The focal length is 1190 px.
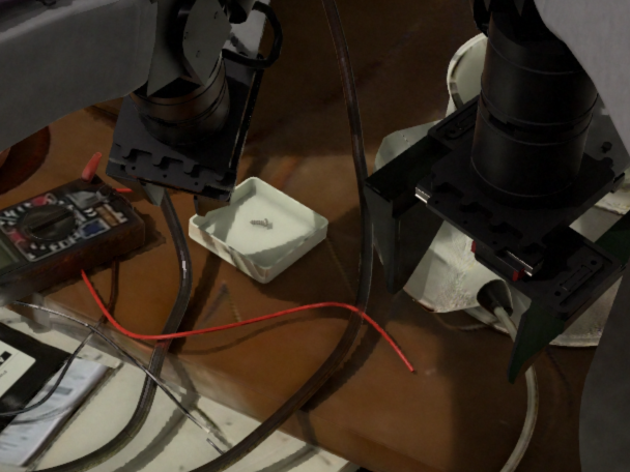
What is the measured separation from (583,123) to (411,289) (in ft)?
0.96

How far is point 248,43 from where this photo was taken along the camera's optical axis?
74.5 centimetres

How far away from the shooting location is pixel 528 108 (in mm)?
568

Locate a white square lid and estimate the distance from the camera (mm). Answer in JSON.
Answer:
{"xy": [303, 226], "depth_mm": 942}

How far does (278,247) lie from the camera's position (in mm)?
920

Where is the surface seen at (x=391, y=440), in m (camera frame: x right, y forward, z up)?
(0.051, 0.795, -0.137)

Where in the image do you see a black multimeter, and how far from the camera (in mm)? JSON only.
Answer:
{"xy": [12, 241], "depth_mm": 863}

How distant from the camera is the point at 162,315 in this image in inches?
33.77

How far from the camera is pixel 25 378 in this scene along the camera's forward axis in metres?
0.84

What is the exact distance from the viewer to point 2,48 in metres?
0.45

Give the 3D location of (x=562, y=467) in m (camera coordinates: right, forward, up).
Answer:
(0.165, 0.793, -0.154)

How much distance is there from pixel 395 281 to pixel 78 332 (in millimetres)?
278

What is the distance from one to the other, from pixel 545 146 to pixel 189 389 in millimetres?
366

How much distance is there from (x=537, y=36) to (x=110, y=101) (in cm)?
52.0

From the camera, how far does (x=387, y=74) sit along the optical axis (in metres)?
1.12

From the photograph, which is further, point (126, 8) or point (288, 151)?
point (288, 151)

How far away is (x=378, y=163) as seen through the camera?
876 millimetres

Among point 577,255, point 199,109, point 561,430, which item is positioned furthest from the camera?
point 561,430

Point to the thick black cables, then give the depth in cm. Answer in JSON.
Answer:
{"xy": [356, 324], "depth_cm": 84.2}

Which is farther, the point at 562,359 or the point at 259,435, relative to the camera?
the point at 562,359
